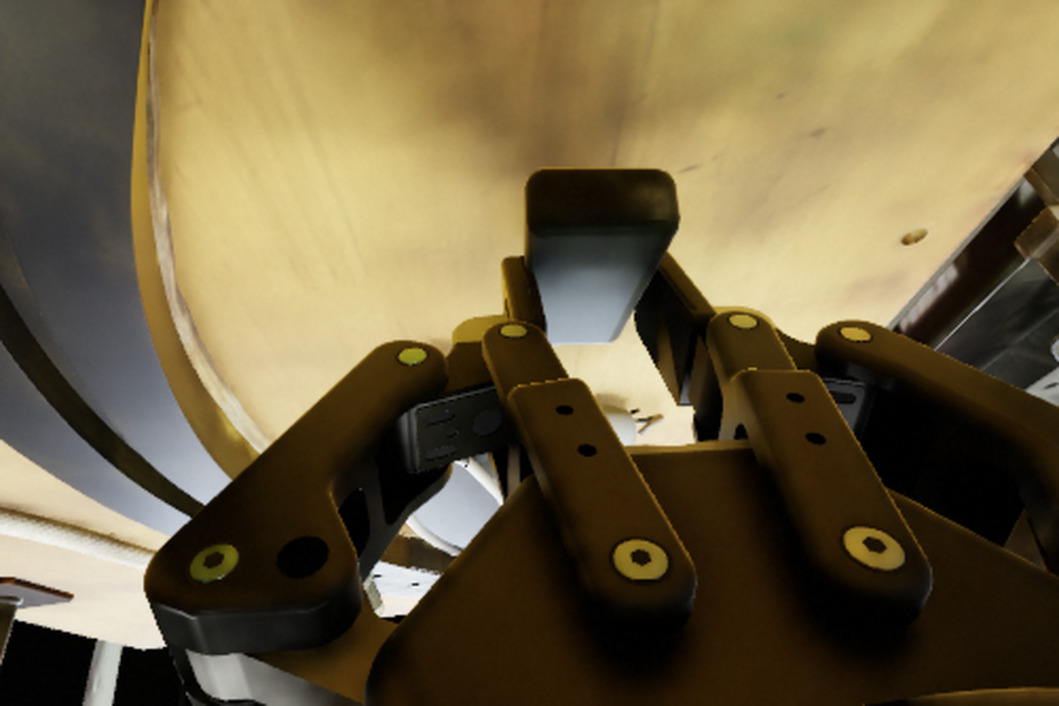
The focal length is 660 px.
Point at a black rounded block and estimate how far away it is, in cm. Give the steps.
Location: (595, 275)
Endpoints: (524, 255), (663, 255)
Size in the image = 663 - 524 = 139 px
Physical size ≈ 3.0 cm
Distance from the camera = focal length * physical size / size in the image = 660 * 3.0 / 139 = 14.2 cm
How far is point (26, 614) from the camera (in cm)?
54.8
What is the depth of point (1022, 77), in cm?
18.2
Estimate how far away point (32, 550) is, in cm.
41.5
